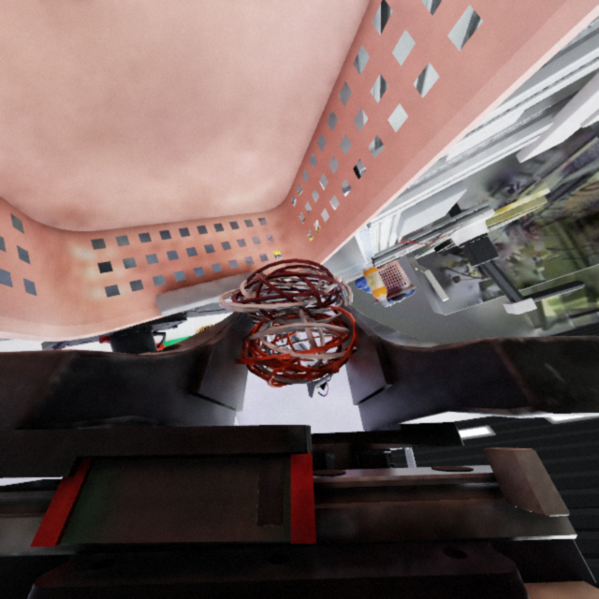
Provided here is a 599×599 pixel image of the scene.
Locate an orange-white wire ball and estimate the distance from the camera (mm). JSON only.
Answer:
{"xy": [285, 312], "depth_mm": 112}

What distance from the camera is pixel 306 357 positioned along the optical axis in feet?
0.30

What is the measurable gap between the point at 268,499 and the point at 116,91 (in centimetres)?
15.8

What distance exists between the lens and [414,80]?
9.4 cm

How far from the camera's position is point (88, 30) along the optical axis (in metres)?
0.07

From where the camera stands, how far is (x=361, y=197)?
0.455ft

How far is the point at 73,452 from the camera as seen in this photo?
2.5 cm

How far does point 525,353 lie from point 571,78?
0.29m

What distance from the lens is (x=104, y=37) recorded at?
78 millimetres

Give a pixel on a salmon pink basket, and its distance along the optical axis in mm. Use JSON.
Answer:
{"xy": [163, 77], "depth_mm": 94}

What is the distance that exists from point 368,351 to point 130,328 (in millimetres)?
423

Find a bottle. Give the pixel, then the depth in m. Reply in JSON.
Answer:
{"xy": [372, 280], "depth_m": 0.925}

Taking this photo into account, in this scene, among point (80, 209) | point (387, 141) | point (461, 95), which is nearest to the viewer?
point (461, 95)

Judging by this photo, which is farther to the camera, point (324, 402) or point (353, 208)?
point (324, 402)

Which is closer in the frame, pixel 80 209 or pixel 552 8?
pixel 552 8

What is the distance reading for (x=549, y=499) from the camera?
0.91 inches

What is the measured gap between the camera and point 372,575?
20 mm

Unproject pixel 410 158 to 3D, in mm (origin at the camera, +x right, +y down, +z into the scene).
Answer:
(58, -74, 106)

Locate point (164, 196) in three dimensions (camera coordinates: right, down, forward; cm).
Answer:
(-10.3, -7.9, 15.5)

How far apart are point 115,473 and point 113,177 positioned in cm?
17.0
